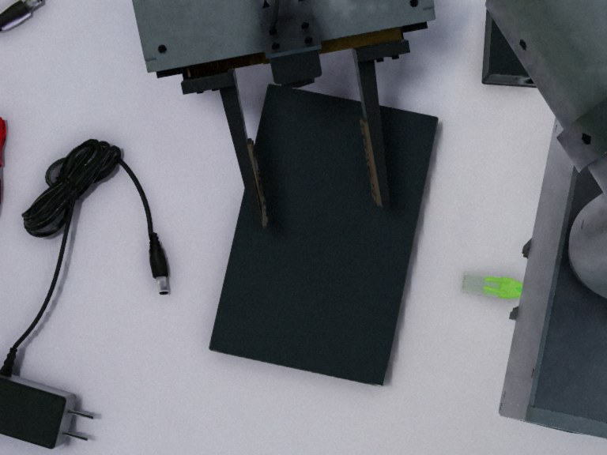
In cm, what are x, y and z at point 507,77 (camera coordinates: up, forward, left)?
(8.8, 68.4, -11.9)

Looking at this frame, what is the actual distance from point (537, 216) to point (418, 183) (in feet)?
0.406

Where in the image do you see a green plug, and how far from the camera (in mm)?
(488, 283), 674 mm

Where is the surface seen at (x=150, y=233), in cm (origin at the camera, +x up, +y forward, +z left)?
(-0.3, 68.9, 9.0)

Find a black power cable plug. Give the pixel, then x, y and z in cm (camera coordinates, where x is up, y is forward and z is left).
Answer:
(160,270), at (-2.5, 68.2, 8.3)

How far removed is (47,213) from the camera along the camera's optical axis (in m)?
0.679

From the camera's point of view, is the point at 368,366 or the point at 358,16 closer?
the point at 358,16

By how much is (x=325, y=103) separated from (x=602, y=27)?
0.358 metres

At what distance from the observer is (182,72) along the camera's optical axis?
0.615m

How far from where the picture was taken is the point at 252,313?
66.3 cm

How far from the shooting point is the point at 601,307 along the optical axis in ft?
1.558

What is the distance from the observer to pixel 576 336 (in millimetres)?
474

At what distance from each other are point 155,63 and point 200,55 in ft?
0.075

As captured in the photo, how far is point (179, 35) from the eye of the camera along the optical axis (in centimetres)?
58.7

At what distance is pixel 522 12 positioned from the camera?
340 millimetres

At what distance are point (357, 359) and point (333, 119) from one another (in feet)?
0.453

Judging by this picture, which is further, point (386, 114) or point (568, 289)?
point (386, 114)

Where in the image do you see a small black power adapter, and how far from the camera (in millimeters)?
[47,425], 653 millimeters

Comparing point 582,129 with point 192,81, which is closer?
point 582,129

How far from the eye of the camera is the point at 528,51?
0.346 meters
